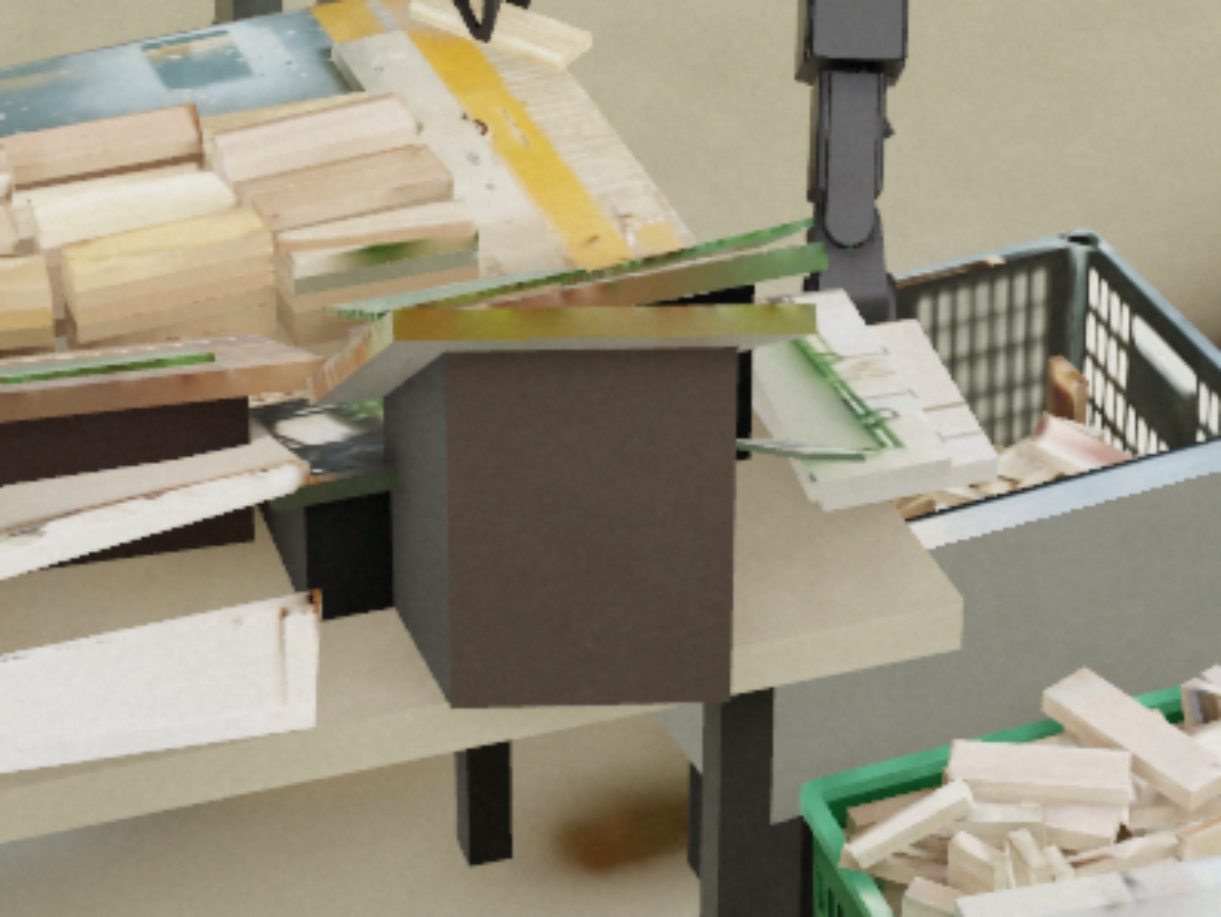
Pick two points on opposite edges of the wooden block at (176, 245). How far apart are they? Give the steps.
Actual span ≈ 15.3 cm
Opposite edges: (65, 268), (266, 227)
Apparent span = √((266 - 65)² + (268 - 227)²) = 205 px
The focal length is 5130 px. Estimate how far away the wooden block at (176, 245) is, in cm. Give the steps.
Depth = focal length × actual span / apparent span = 5130 × 15.3 / 205 = 382.9 cm
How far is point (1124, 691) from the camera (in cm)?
432.2
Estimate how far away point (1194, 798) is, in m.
4.089
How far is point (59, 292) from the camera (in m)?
3.830
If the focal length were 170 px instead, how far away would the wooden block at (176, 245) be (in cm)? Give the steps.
Depth = focal length × actual span / apparent span = 170 × 15.3 / 205 = 12.7 cm
